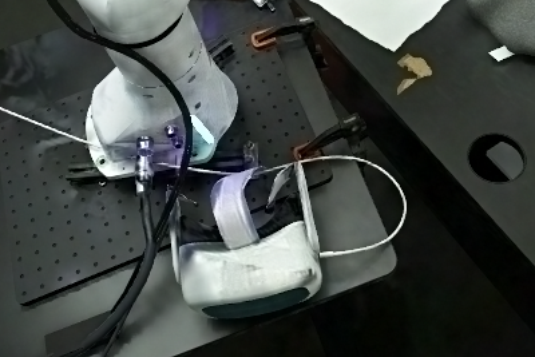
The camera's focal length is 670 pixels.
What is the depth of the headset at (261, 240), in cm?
82.6
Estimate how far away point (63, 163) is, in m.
0.992
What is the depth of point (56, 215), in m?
0.946
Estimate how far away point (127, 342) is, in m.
0.843
